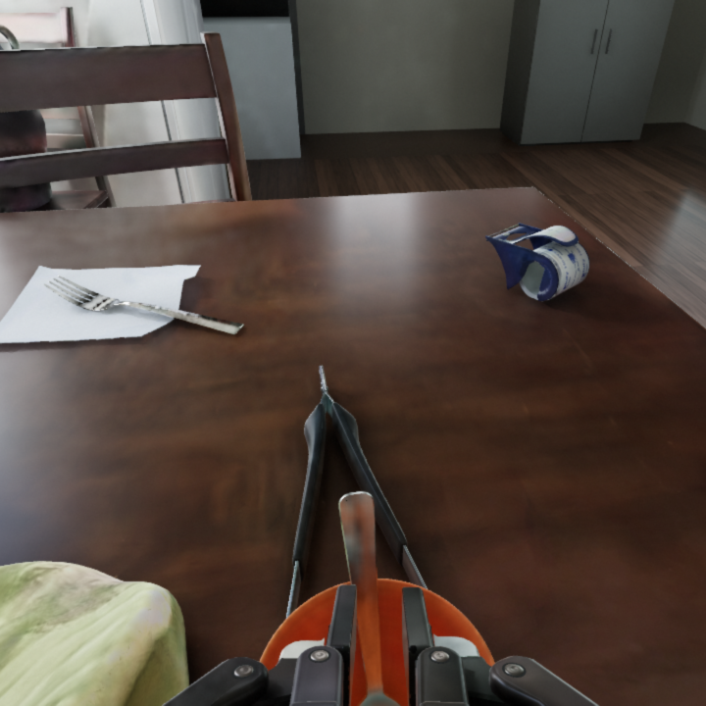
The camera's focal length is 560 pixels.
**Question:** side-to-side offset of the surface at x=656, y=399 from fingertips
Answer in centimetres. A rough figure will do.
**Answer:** right by 21 centimeters

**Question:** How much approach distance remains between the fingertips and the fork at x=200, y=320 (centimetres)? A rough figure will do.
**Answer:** 32 centimeters

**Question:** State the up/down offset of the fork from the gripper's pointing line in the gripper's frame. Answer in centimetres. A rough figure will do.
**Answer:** up by 10 centimeters

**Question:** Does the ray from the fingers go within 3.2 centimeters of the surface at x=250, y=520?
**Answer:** no

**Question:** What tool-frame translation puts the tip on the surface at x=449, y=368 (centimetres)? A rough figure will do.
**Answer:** right by 6 centimeters, up by 6 centimeters and forward by 27 centimeters

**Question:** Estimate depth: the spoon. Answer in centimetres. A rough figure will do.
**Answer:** 20 centimeters

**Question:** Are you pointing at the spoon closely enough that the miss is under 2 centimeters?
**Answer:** yes

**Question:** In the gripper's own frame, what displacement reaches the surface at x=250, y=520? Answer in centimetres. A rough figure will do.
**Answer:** left by 8 centimeters, down by 2 centimeters and forward by 14 centimeters

